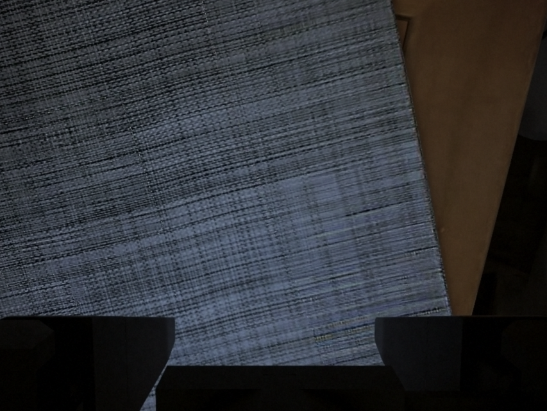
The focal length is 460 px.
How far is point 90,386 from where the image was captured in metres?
0.124

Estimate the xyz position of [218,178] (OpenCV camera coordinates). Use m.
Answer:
(-0.035, -0.017, 0.290)

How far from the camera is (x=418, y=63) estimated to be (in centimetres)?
28.2

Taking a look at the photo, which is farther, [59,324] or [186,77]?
[186,77]

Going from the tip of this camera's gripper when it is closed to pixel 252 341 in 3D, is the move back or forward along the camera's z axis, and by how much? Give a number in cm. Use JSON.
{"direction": "forward", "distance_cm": 11.0}

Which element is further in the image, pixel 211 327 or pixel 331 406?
pixel 211 327

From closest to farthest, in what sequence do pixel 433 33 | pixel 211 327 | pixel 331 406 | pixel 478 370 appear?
pixel 331 406 < pixel 478 370 < pixel 433 33 < pixel 211 327

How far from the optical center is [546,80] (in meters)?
0.529

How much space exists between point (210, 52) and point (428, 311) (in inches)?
8.55

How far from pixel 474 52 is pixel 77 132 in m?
0.251

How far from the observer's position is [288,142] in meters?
0.287

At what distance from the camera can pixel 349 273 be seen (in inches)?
11.74

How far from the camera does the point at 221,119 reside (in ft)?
0.933

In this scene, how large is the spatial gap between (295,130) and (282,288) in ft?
0.337

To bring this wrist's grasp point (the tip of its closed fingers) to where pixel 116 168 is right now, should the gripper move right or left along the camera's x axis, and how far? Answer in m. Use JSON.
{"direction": "left", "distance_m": 0.100}

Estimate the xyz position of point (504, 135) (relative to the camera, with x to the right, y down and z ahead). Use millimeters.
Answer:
(146, -44, 288)

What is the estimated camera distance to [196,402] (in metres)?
0.088

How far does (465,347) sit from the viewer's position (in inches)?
4.87

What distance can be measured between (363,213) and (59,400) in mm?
215

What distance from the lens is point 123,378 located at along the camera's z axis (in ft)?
0.465

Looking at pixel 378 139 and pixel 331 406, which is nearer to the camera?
pixel 331 406

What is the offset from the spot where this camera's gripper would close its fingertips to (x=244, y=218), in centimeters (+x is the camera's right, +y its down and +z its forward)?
(-2.0, -4.3, 9.9)

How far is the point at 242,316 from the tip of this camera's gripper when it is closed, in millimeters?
111

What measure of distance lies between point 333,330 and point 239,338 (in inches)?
2.49

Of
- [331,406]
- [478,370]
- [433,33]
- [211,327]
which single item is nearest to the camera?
[331,406]

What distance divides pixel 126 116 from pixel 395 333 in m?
0.207

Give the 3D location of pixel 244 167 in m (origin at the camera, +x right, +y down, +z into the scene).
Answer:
(-0.018, -0.024, 0.289)
